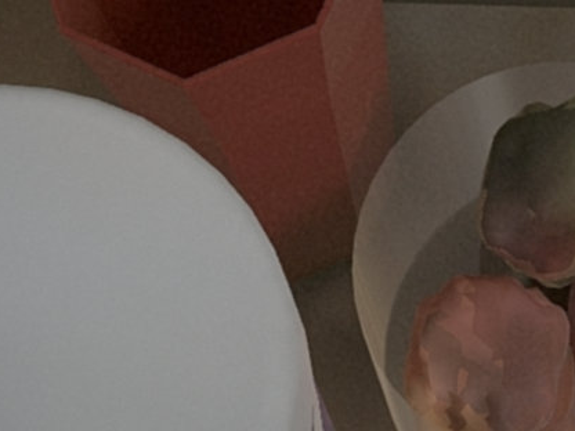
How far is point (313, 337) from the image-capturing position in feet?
2.662

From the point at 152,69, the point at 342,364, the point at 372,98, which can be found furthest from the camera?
the point at 342,364

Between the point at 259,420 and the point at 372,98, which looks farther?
the point at 372,98

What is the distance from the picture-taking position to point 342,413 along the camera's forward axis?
2.635ft

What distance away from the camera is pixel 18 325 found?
57.3 cm

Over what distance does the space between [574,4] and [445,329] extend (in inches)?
7.30

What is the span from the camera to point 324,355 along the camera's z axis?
80.9 centimetres

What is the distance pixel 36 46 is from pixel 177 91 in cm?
17.7

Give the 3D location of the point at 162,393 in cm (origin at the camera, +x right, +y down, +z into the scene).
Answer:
(-2.1, 3.0, 56.5)

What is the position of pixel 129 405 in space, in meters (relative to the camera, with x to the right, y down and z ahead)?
(-0.027, 0.032, 0.565)

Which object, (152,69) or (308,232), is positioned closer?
(152,69)

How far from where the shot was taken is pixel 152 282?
1.879 ft

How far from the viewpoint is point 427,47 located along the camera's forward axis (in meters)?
0.836

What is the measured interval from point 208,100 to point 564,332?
0.089 metres

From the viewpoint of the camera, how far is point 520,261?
0.701 metres

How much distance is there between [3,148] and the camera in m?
0.586

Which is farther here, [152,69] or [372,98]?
[372,98]

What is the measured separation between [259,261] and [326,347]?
0.787 feet

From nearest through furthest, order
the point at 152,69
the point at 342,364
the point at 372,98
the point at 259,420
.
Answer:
the point at 259,420
the point at 152,69
the point at 372,98
the point at 342,364

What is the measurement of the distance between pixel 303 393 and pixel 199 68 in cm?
24.1

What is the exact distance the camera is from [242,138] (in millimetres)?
716

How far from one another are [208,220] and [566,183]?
0.142 m

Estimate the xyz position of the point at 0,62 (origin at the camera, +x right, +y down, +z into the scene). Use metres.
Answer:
(-0.073, -0.039, 0.852)
